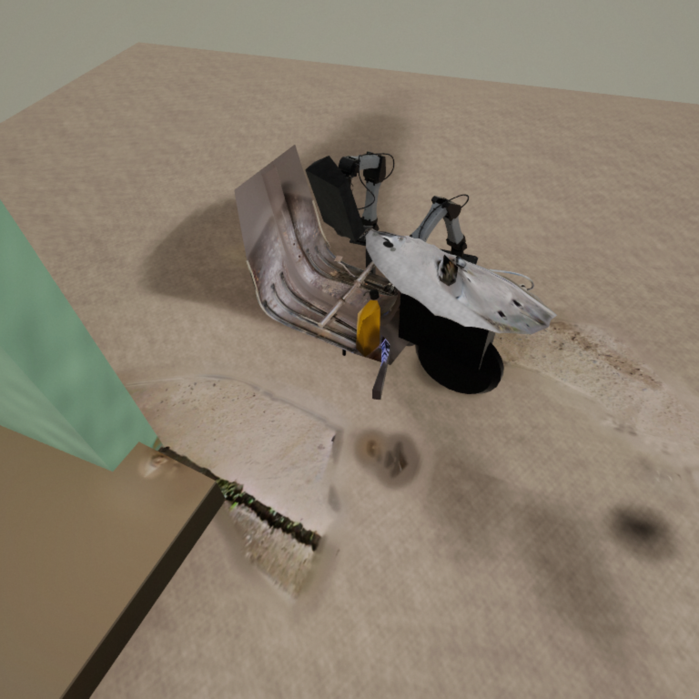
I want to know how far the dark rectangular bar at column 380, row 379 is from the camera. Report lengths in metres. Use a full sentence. The dark rectangular bar at column 380, row 379 sits 1.97 m from the camera.
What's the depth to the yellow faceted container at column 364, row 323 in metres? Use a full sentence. Seen from the camera, the yellow faceted container at column 364, row 323 lies at a depth of 2.02 m.
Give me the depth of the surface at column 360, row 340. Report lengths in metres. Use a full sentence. The distance between the lens and the surface at column 360, row 340 is 2.09 m.
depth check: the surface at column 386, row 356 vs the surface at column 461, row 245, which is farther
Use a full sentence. As for the surface at column 386, row 356 and the surface at column 461, row 245, the farther away is the surface at column 461, row 245.
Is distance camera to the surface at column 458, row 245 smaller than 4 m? Yep.
